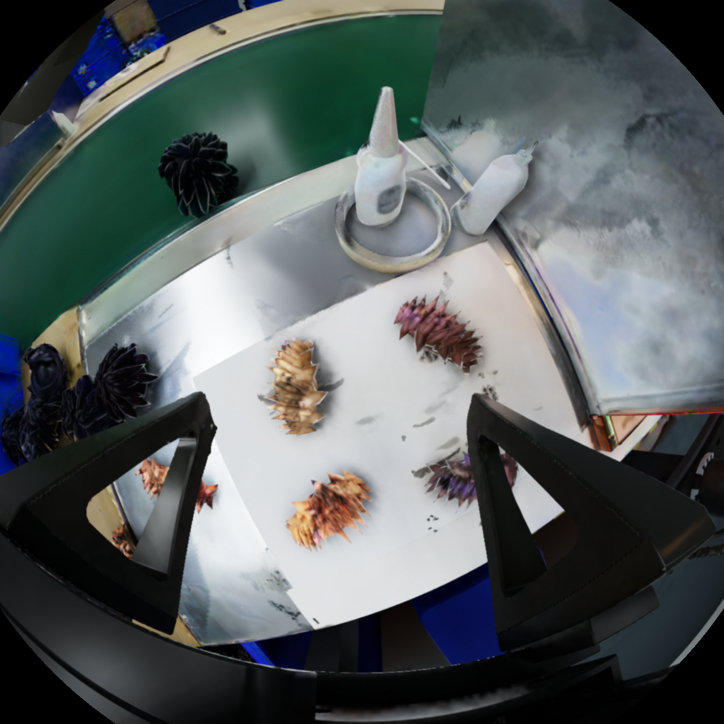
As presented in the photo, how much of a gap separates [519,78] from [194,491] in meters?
0.25

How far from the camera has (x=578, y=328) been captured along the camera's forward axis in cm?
17.2

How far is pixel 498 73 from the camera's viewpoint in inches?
4.32

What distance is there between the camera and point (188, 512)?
0.07 metres

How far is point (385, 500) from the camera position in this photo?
185 mm

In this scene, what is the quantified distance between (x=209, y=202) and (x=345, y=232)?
12.6 cm

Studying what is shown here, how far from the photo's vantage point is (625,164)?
8.1 centimetres

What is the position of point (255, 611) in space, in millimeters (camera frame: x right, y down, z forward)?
(-84, 198, 171)

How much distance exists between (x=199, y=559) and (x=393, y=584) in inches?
5.90

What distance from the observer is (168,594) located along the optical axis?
0.05 meters

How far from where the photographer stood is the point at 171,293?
20.6cm

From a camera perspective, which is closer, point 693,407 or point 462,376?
point 693,407

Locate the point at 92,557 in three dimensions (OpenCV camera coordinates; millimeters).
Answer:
(-54, 39, 34)

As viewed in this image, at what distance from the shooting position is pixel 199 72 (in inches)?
10.64

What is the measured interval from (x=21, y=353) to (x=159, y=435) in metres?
0.41

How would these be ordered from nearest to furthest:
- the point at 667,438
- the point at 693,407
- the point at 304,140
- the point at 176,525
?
the point at 176,525 → the point at 693,407 → the point at 304,140 → the point at 667,438

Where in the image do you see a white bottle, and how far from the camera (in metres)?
(372, 210), 0.190 metres

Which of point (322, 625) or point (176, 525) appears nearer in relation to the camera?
point (176, 525)

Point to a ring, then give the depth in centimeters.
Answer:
(340, 210), 20.0 centimeters
